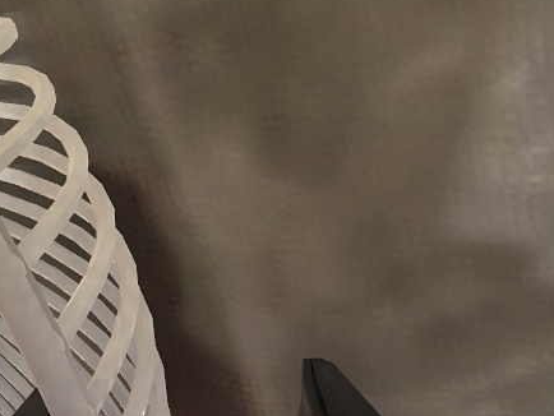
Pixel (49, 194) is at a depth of 0.100m.
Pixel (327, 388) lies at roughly 0.096m from the camera.
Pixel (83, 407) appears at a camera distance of 0.063m.
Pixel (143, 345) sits 0.084m from the camera.
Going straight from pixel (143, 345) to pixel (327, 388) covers 0.025m.
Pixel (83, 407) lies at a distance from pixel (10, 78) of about 0.044m.
